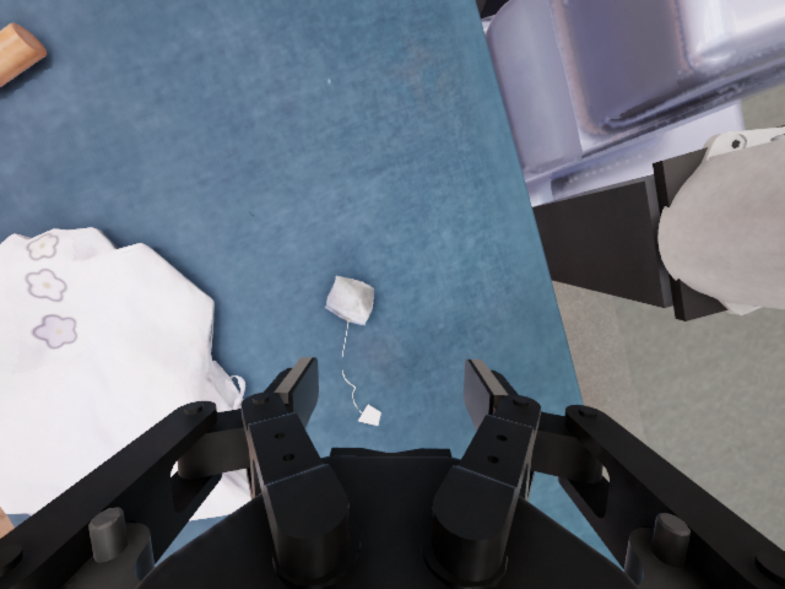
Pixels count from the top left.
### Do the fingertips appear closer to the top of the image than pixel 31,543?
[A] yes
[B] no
[A] yes

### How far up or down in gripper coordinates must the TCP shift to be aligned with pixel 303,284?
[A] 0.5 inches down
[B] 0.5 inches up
[B] 0.5 inches up

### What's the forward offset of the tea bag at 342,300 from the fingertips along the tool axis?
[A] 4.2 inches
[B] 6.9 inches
[B] 6.9 inches

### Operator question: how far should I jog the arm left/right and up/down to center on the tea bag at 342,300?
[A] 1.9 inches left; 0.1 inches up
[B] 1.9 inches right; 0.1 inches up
[A] 1.9 inches left; 0.1 inches up

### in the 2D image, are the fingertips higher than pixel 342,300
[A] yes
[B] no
[B] no

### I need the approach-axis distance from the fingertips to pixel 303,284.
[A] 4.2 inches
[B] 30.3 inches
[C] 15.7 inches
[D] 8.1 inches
[D] 8.1 inches

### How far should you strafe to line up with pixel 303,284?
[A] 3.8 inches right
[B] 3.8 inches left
[B] 3.8 inches left

